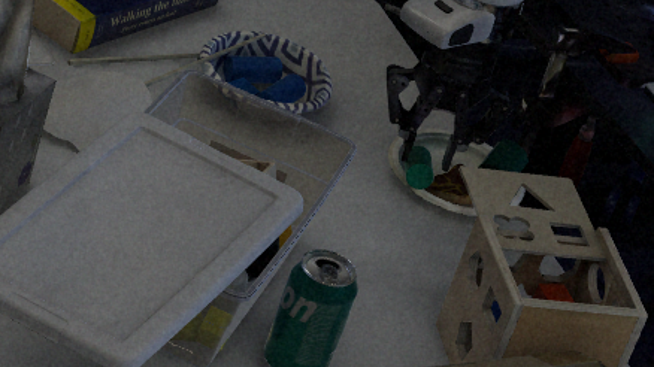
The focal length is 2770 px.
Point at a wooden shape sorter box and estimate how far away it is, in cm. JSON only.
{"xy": [480, 269], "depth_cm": 273.4}
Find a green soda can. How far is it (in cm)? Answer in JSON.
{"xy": [296, 357], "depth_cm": 261.2}
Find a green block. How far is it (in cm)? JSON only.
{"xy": [420, 176], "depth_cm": 293.6}
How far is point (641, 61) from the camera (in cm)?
300.4
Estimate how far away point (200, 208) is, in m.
2.61
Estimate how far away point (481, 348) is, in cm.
265.6
